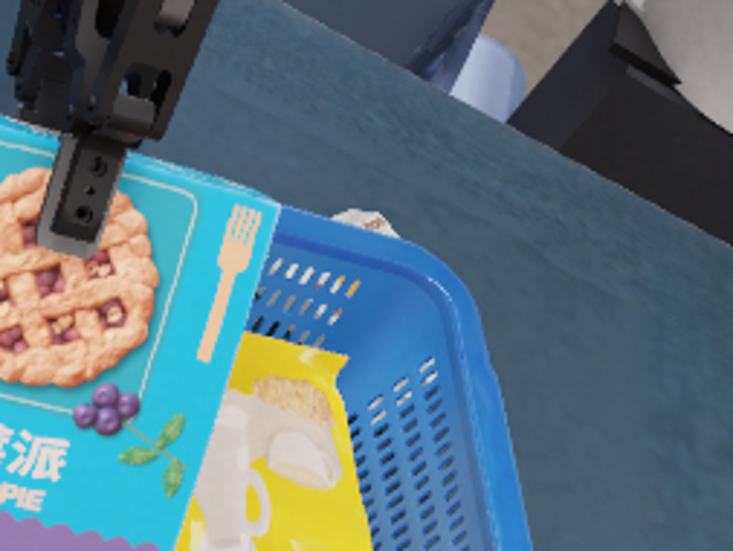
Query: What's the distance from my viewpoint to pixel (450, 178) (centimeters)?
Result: 118.3 cm
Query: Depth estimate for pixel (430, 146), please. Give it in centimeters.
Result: 119.1 cm
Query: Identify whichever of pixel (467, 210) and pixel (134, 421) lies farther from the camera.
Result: pixel (467, 210)
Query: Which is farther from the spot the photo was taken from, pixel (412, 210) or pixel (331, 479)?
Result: pixel (412, 210)
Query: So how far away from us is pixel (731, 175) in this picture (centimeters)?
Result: 136.7 cm
